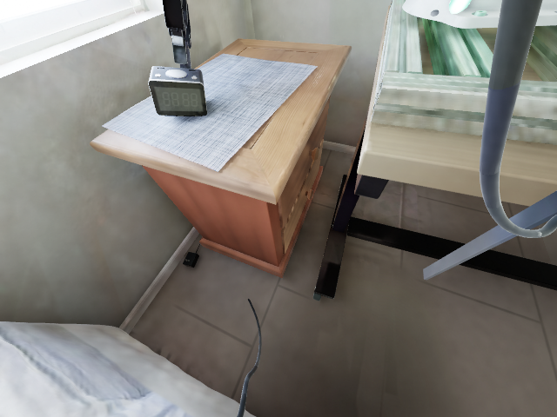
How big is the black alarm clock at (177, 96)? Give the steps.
Actual size ≈ 9.7 cm
Edges: (177, 67), (177, 116)
Size in pixels = 116 - 67 = 49 px
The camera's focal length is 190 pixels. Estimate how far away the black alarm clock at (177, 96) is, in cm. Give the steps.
Depth = focal length · actual size / size in pixels = 190 · 9.7 / 49 = 37.6 cm
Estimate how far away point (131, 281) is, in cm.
70.0
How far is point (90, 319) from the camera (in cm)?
59.9
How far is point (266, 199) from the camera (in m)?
0.314
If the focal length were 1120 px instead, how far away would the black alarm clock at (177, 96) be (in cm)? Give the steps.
Depth = focal length · actual size / size in pixels = 1120 · 9.7 / 49 = 221.7 cm
